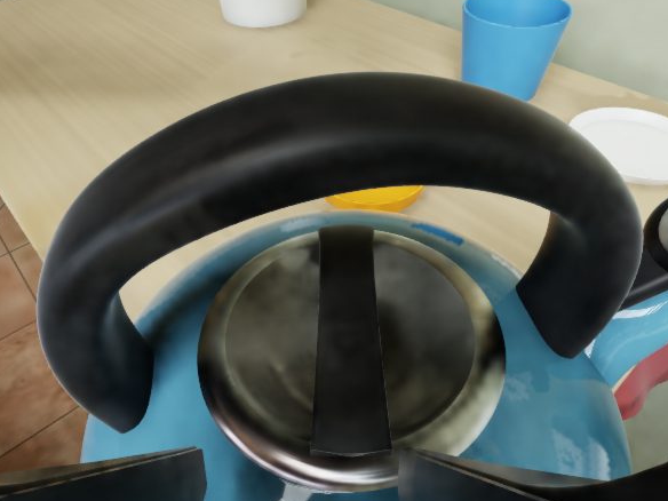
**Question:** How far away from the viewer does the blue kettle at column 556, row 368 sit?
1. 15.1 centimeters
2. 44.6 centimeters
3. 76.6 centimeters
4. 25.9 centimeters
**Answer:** 1

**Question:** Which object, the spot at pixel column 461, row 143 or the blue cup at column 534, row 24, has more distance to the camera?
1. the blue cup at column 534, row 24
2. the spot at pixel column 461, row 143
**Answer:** 1

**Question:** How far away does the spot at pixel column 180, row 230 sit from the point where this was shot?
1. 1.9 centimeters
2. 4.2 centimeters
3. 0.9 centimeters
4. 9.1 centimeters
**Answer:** 4

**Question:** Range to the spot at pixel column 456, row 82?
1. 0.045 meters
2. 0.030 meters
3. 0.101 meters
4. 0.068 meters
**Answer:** 3

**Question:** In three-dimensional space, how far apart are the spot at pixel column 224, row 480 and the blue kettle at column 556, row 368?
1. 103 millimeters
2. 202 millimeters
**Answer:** 1

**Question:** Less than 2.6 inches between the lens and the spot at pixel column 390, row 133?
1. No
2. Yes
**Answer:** 1

